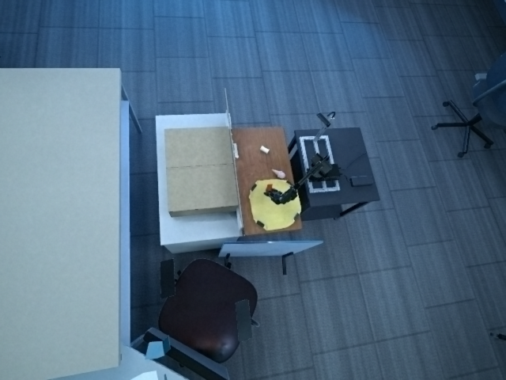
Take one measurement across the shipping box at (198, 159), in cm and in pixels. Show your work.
Actual span ≈ 51.7 cm
Opposite edges: (195, 127), (204, 214)
Span in pixels = √((204 − 195)² + (214 − 127)²) = 87 px
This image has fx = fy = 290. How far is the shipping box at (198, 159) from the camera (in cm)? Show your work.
Distance = focal length × actual span ÷ span in pixels = 290 × 51.7 ÷ 87 = 172.3 cm
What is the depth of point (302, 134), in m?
1.888
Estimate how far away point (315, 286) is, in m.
2.224
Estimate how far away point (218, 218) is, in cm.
168.1
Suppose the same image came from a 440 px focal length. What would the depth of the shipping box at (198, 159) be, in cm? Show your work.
Distance = focal length × actual span ÷ span in pixels = 440 × 51.7 ÷ 87 = 261.5 cm
